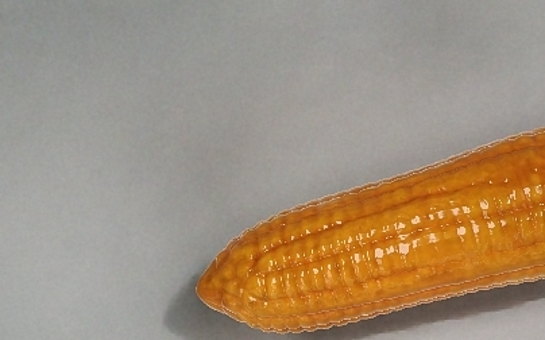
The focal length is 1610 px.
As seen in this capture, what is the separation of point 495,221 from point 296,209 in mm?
63

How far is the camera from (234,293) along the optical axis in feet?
1.563

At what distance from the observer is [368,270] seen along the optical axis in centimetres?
46.0

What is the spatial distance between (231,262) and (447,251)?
0.066m

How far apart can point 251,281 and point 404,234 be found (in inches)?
1.89

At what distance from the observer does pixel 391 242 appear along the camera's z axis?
0.459m

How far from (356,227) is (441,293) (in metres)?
0.031

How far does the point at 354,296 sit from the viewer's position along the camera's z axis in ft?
1.521

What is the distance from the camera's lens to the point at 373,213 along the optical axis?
46.4 cm

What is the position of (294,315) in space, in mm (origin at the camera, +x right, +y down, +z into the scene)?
(6, 42, 471)

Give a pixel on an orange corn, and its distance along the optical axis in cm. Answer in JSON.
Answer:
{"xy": [441, 250], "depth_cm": 45.5}

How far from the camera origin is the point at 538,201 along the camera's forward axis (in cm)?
45.0

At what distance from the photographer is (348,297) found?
46.4 centimetres

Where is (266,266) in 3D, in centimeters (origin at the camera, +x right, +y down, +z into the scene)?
(-0.2, 2.8, 47.1)

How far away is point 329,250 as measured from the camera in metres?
0.464
